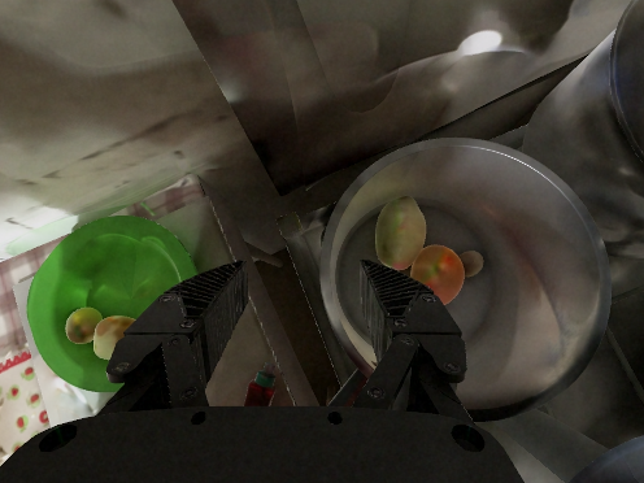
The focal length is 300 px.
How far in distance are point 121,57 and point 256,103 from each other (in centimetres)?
12.4

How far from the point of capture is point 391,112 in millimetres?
318

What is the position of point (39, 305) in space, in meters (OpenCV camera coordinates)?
(-0.342, 0.078, 0.365)

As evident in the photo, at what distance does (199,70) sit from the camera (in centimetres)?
30.4

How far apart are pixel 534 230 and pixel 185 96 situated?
358mm

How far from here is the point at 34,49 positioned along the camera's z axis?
0.216 m

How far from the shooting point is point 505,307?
28.7cm

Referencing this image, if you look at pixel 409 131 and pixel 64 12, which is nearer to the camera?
pixel 64 12

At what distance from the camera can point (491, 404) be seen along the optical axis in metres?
0.188

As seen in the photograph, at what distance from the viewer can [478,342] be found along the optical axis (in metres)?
0.292

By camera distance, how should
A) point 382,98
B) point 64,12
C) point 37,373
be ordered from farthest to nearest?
point 37,373, point 382,98, point 64,12

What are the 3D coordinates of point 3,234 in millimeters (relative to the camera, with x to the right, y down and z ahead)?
(-389, -9, 368)

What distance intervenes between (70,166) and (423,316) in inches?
15.49

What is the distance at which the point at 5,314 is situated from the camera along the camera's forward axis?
406 mm

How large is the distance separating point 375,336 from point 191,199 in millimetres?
366

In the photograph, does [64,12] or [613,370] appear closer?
[64,12]

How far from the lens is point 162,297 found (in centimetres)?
12.6
